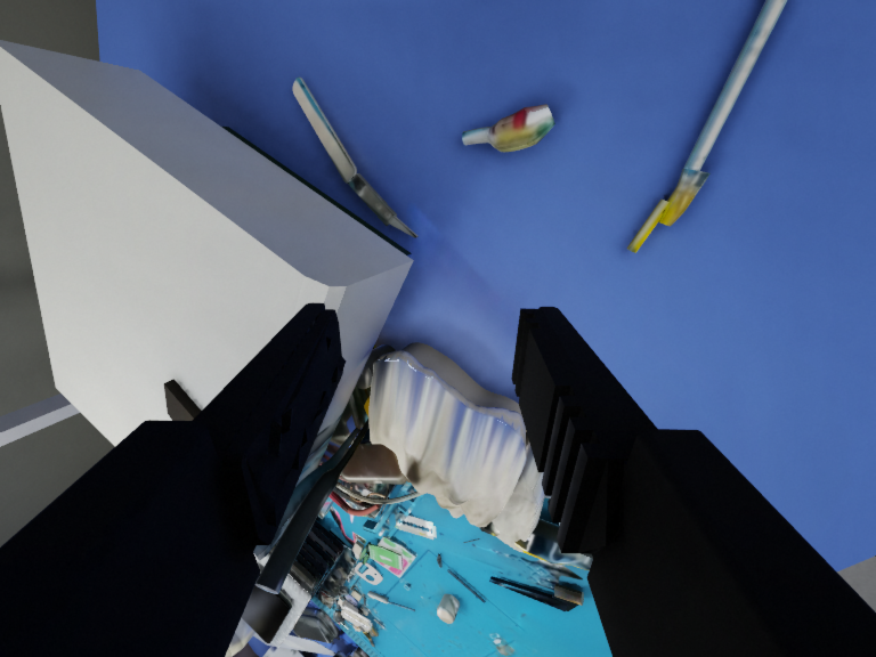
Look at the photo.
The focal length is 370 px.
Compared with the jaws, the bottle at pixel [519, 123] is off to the right.
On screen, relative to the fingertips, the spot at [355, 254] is higher.
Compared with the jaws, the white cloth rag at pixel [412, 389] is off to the left.
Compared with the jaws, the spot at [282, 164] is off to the left.
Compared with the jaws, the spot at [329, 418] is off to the left.
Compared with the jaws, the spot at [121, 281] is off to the left.
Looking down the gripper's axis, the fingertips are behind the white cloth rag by 13.0 cm.
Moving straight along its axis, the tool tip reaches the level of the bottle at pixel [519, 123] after 14.0 cm.
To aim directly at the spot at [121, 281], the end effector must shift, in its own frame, down.
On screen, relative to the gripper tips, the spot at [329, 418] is lower.
